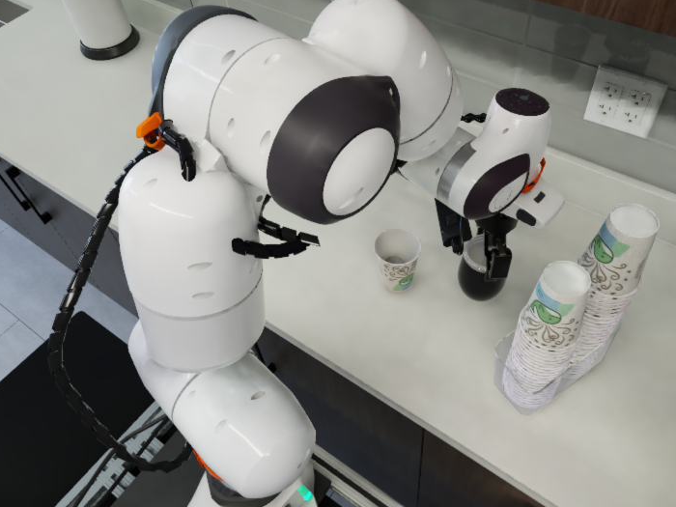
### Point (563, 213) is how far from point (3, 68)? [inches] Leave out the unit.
64.2

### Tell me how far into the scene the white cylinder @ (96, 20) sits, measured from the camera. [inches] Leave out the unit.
64.8

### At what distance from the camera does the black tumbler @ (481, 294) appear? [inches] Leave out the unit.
40.4

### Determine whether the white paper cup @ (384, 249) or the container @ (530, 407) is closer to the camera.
container

